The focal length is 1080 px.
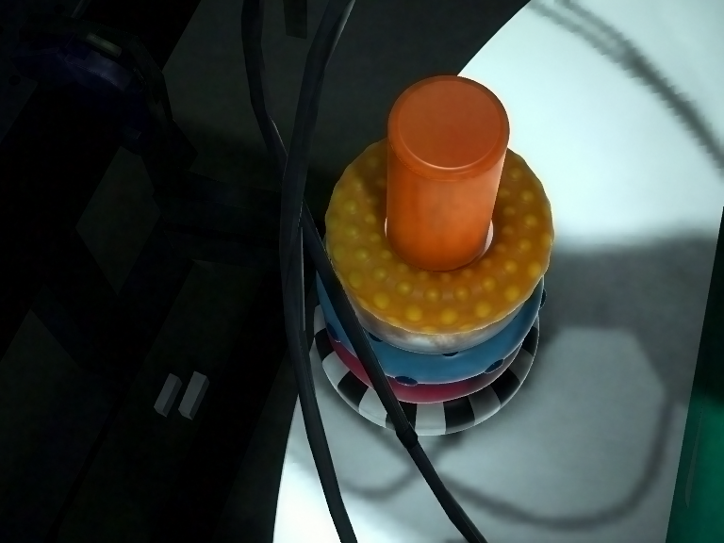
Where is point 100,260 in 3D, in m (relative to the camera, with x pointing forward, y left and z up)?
(1.655, 0.403, 0.017)

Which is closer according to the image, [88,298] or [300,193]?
[300,193]

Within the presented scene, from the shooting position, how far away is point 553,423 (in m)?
0.50

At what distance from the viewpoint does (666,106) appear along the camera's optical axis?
563 mm

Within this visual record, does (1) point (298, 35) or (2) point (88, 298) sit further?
(2) point (88, 298)

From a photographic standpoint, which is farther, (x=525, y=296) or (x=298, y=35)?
(x=298, y=35)

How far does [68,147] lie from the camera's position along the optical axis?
0.56 metres

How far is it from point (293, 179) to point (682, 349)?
0.34m

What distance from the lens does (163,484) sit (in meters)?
1.51

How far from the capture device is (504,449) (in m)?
0.49

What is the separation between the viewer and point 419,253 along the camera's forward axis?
391 mm

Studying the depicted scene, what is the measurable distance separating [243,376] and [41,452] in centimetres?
29.2

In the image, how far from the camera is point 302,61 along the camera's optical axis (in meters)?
1.79

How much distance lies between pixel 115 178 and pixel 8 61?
1.17 meters

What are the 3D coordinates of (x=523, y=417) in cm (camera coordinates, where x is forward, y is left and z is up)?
(49.7, -7.5, -6.7)

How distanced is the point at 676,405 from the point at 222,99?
1.37 meters

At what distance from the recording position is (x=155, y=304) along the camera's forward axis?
1.51 meters
